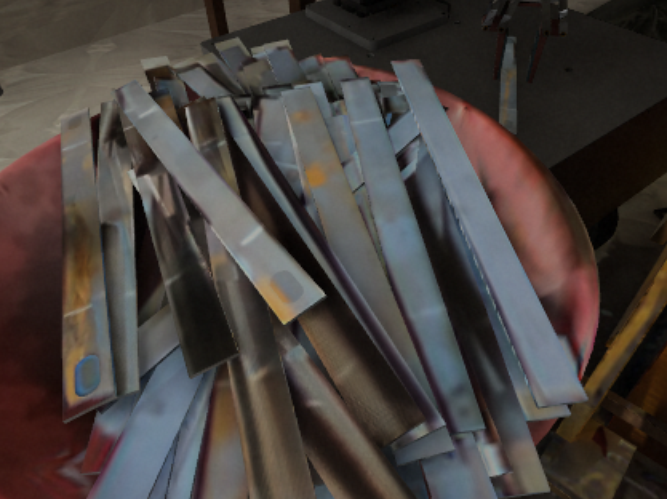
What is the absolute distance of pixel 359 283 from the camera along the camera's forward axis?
0.802ft

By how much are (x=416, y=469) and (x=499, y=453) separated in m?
0.031

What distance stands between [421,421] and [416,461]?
1.4cm

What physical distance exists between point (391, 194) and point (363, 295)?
2.94 inches

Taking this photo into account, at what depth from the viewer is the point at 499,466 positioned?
190 mm

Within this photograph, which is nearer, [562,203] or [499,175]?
[562,203]

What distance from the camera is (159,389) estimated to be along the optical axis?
0.221m

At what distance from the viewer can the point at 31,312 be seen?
0.311 m

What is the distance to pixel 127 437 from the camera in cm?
20.7

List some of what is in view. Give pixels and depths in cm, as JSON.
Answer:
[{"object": "blank metal strip", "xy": [242, 136], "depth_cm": 33.2}, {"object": "stained strip", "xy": [90, 362], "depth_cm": 22.4}, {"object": "heaped metal strip", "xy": [453, 408], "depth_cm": 20.1}]

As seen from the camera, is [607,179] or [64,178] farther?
[607,179]

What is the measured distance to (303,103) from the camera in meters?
0.362

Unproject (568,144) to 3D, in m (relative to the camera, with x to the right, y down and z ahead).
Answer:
(0.279, -0.124, 0.616)

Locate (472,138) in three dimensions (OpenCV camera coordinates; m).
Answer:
(0.097, -0.078, 0.363)

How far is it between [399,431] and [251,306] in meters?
0.084

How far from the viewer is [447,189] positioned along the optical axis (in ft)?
0.975

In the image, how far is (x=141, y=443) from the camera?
8.09 inches
